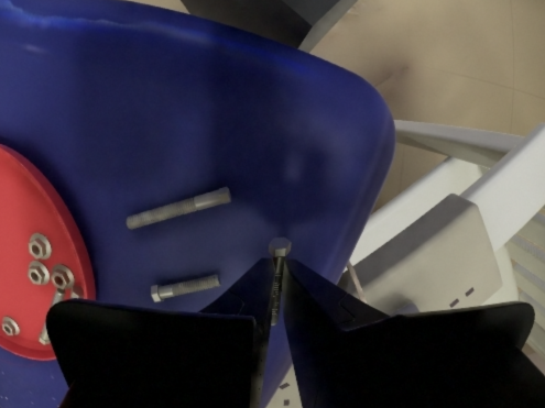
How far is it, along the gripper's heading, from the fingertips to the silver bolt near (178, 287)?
Along where the gripper points, the separation between its tips and the silver bolt near (178, 287) is 1.9 centimetres.
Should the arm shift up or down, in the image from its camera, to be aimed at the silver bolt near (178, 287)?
In my own camera frame, to point at the silver bolt near (178, 287) I have to go down.
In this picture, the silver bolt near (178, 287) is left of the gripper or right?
In the photo, the silver bolt near (178, 287) is found to the left of the gripper.
